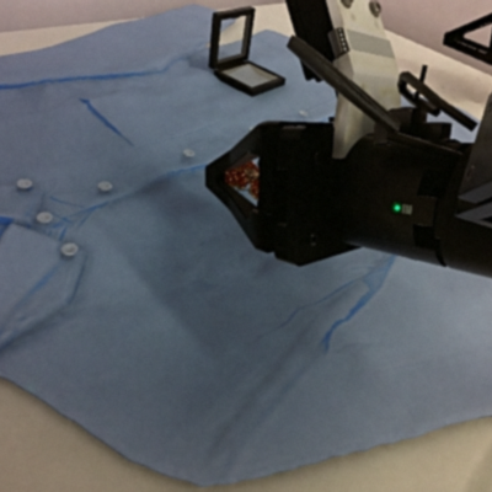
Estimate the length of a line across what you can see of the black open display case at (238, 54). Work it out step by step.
Physical size ≈ 10.6 cm
Endpoints: (220, 11), (256, 95)
Apparent size = √((256 − 220)² + (95 − 11)²) = 91 px
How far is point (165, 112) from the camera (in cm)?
47.6
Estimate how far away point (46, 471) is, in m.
0.21
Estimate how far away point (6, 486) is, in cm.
20.4
